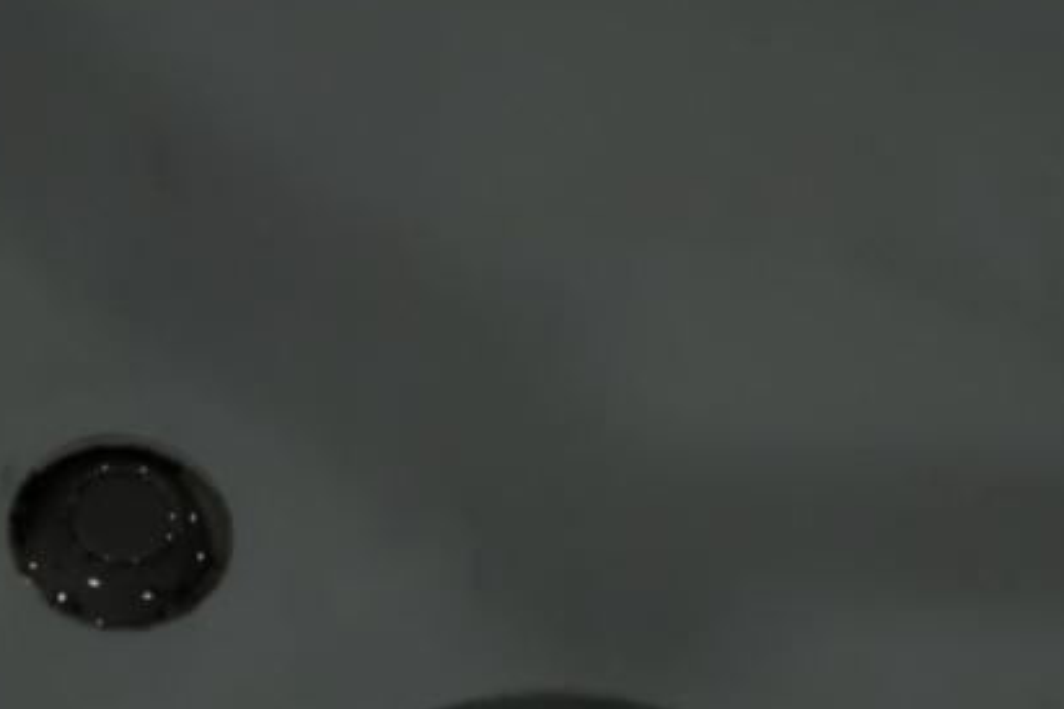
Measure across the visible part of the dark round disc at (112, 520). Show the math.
Real size: about 2.3 cm
Edges: (67, 520), (178, 520)
Apparent size = 178 - 67 = 111 px
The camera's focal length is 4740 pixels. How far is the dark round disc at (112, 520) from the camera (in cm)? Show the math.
Distance = focal length * real size / apparent size = 4740 * 2.3 / 111 = 98.2 cm
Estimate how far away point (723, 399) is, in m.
1.03
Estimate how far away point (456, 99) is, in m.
1.06
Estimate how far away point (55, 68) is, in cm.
105.2
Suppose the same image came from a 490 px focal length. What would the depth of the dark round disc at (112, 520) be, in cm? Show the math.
Distance = focal length * real size / apparent size = 490 * 2.3 / 111 = 10.2 cm
